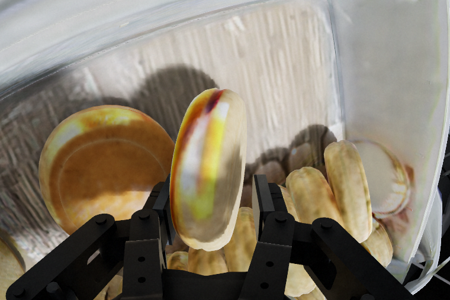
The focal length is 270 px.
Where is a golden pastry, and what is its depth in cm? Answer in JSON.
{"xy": [203, 138], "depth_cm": 11.5}
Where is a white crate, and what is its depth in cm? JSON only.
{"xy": [395, 1], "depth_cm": 16.0}
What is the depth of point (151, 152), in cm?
14.8
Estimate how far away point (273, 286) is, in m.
0.066
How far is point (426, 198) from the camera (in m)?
0.200
